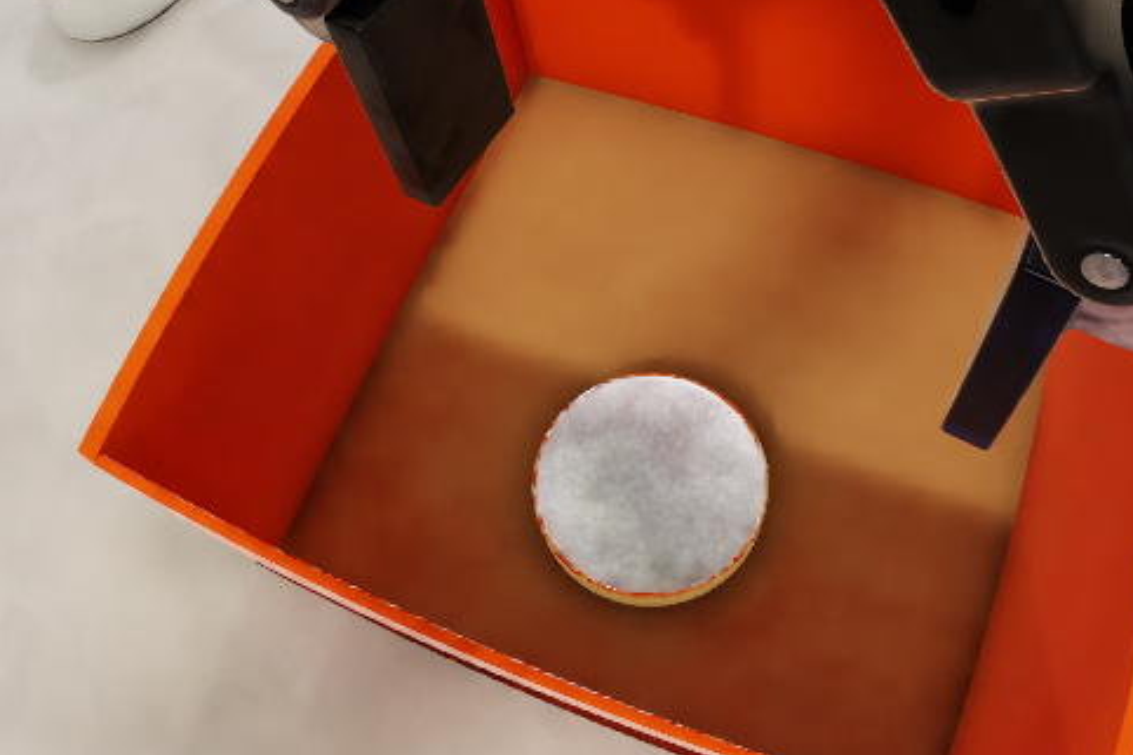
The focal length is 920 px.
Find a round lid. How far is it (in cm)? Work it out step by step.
Pixel: (638, 480)
Endpoints: (531, 490), (768, 490)
Apparent size = 768 - 531 = 237 px
Real size: about 6.3 cm
Depth = focal length * real size / apparent size = 920 * 6.3 / 237 = 24.5 cm
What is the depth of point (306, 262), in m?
0.224
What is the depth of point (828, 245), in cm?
28.2
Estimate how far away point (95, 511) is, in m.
0.263
